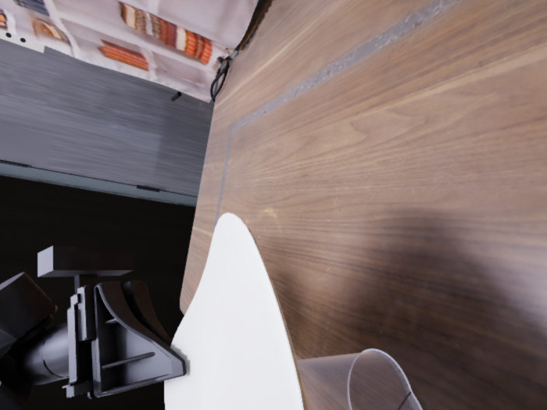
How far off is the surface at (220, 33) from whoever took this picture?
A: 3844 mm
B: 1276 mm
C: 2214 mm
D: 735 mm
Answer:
D: 735 mm
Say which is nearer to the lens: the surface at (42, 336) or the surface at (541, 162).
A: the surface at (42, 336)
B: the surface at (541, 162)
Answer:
B: the surface at (541, 162)
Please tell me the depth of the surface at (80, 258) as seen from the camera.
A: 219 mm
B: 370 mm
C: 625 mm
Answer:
B: 370 mm
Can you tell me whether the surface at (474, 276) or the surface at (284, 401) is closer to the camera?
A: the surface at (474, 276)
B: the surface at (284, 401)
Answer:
B: the surface at (284, 401)
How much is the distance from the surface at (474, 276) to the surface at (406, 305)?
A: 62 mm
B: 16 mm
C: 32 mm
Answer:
A: 62 mm
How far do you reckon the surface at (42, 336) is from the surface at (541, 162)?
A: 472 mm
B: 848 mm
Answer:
A: 472 mm
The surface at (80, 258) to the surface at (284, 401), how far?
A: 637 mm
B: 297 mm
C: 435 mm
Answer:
B: 297 mm
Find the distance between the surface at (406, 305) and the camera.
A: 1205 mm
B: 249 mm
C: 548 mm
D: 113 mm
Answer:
B: 249 mm
